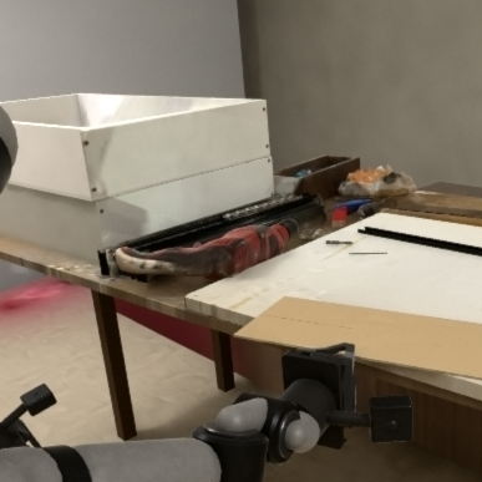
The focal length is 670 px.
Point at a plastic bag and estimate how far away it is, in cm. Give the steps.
Location: (375, 182)
Endpoints: (346, 181), (412, 181)
Size in pixels = 412 - 346 = 66 px
Actual size ~ 15.4 cm
Depth = focal length * actual size / size in pixels = 670 * 15.4 / 66 = 156.3 cm
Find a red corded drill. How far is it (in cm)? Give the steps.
Location: (237, 258)
Endpoints: (128, 271), (285, 245)
Size in pixels = sqrt((285 - 128)**2 + (271 - 245)**2) = 159 px
Actual size ~ 27.2 cm
Depth = focal length * actual size / size in pixels = 670 * 27.2 / 159 = 114.6 cm
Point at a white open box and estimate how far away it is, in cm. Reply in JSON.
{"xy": [110, 138], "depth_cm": 116.1}
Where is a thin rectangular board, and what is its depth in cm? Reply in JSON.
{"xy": [316, 324], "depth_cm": 86.9}
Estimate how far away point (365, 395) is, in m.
2.080
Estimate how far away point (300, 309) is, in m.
0.918
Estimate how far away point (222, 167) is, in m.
1.376
